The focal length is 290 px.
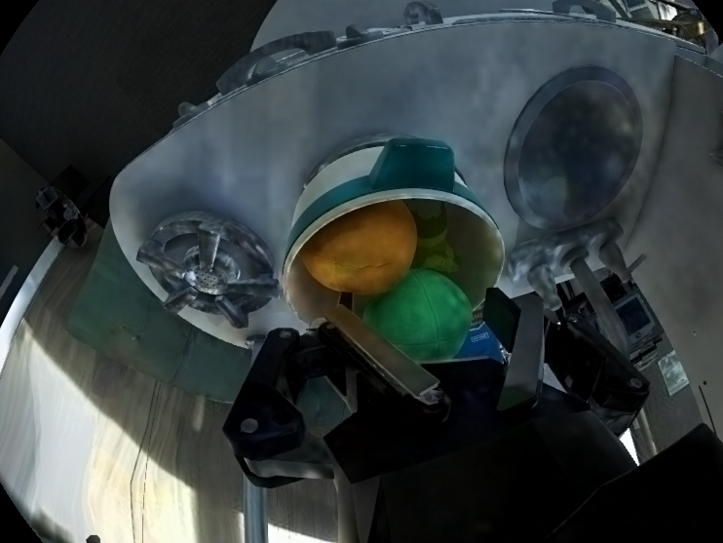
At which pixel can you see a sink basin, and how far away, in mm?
(594, 117), 196 mm

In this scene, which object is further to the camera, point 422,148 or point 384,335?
point 384,335

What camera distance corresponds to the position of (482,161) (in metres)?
0.193

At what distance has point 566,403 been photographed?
0.226 feet

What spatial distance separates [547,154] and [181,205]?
352mm

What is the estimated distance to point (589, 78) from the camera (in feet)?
0.438

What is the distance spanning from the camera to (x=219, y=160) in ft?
0.580

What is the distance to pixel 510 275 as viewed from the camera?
280 millimetres

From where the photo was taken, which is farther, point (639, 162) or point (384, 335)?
point (639, 162)

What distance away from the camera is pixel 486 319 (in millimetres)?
157

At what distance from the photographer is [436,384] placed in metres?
0.071

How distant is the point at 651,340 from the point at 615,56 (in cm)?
161.7

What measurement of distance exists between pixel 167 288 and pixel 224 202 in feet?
0.414

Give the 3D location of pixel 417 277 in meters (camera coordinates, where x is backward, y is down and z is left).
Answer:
(-0.155, 0.003, -0.030)

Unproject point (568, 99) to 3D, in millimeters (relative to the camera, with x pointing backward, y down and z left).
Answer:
(-197, -165, -200)

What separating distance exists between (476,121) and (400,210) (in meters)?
0.099

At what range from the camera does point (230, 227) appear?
209 mm

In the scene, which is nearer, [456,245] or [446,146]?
[446,146]
